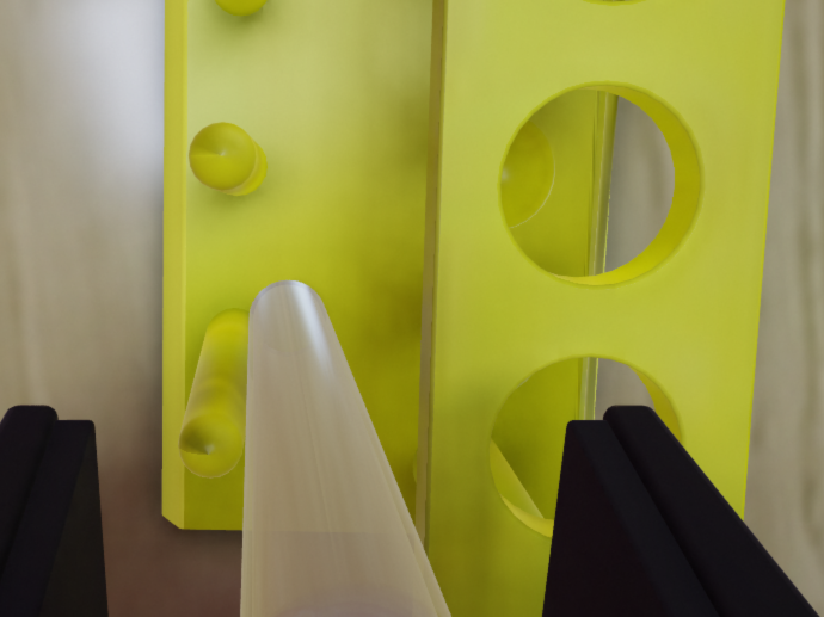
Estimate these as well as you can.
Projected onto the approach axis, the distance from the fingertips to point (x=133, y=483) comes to 11.1 cm.
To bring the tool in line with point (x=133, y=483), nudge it left.
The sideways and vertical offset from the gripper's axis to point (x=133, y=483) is 3.2 cm to the left and 6.7 cm down.
